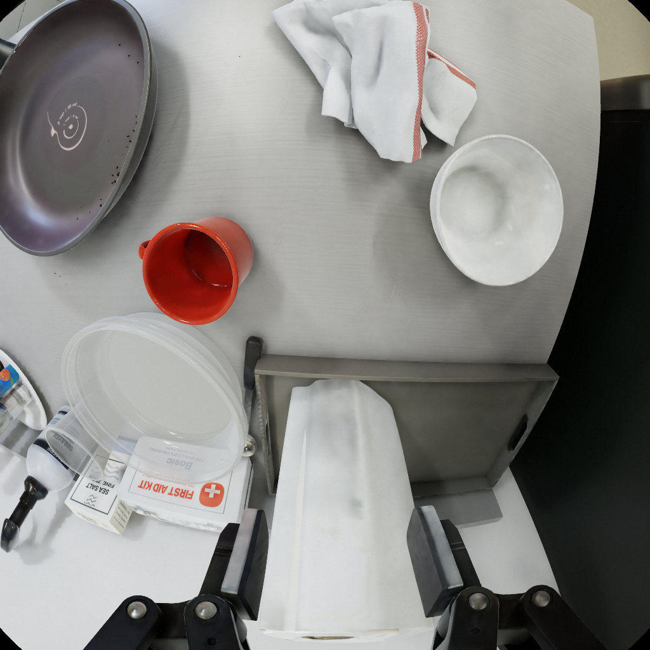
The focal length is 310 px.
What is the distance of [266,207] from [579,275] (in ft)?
1.546

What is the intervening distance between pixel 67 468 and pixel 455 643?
58.9 cm

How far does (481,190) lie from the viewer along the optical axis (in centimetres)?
26.4

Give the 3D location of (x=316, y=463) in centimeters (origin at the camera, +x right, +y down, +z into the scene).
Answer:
(-0.8, 12.6, 25.9)

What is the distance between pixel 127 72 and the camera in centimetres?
20.1

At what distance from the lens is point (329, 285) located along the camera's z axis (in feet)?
1.057

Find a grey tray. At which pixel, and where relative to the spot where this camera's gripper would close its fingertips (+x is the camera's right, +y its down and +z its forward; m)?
(473, 416), offset (0.216, 0.064, 0.307)

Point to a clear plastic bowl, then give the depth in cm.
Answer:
(168, 404), 37.9 cm

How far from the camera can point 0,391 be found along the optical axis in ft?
1.131

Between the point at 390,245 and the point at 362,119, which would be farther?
the point at 390,245

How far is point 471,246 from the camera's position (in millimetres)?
280

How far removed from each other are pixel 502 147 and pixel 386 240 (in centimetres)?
14.8

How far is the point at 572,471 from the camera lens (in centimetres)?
33.0

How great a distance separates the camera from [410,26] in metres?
0.138

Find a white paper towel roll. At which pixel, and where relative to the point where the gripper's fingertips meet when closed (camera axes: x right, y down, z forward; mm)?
(315,596), offset (-11, 110, 51)

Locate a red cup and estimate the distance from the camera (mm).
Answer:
(192, 287), 298 mm

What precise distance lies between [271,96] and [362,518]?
37.7 cm

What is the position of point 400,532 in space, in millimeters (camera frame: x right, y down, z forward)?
(62, 170, 207)

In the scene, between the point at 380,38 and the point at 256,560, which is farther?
the point at 380,38

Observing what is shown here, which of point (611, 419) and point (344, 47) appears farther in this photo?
point (611, 419)

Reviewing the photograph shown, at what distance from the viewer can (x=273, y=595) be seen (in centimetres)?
15.6

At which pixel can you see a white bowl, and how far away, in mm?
(501, 179), 250 mm
